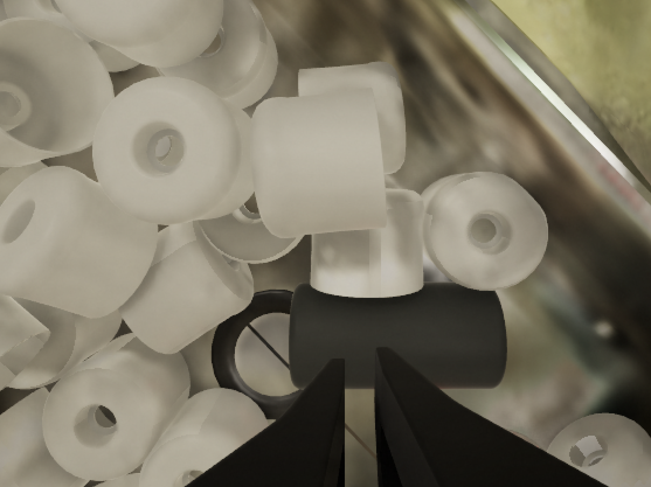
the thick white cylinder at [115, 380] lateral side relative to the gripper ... Left
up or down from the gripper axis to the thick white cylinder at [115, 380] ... Down
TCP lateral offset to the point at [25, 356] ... Left by 15.5 cm
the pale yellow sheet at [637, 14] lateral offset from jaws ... Right by 7.0 cm
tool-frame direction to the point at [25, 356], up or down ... Down
